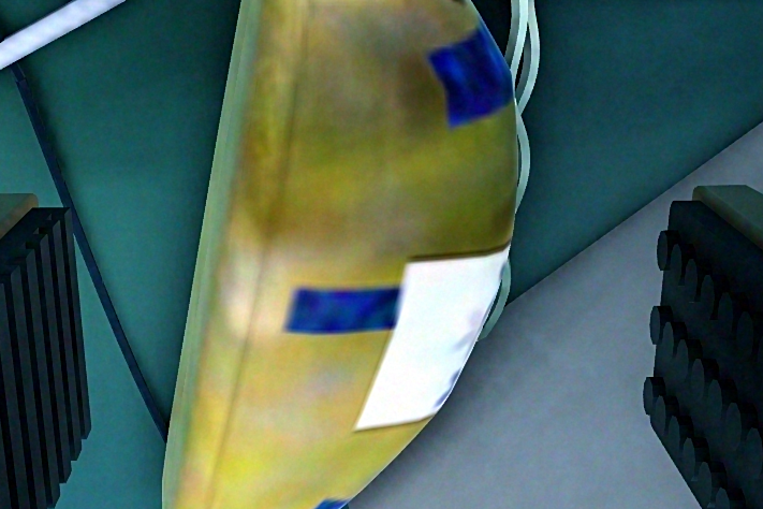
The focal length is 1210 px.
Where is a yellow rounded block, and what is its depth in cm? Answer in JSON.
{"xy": [305, 235], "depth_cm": 12.9}
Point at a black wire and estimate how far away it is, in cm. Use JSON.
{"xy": [113, 319], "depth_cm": 16.6}
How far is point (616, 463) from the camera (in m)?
0.147
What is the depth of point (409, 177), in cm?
12.8
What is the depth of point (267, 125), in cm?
12.3
